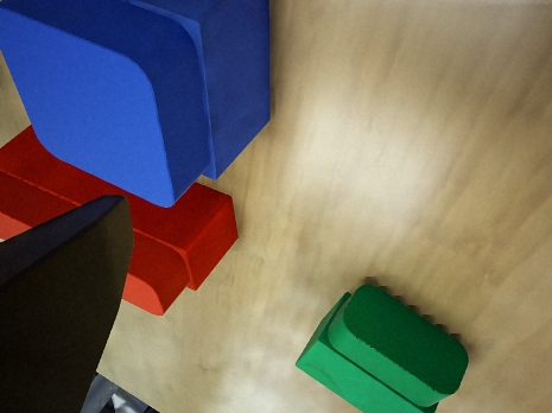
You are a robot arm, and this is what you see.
Q1. Forward distance along the approach axis, fingertips to point x=56, y=190?
A1. 16.2 cm.

Q2. Up or down relative to the camera picture to get the arm pointing at the green block at x=395, y=340?
A2. Down.

Q3. I need the approach-axis distance from the fingertips to the green block at x=395, y=340.
A3. 10.4 cm.

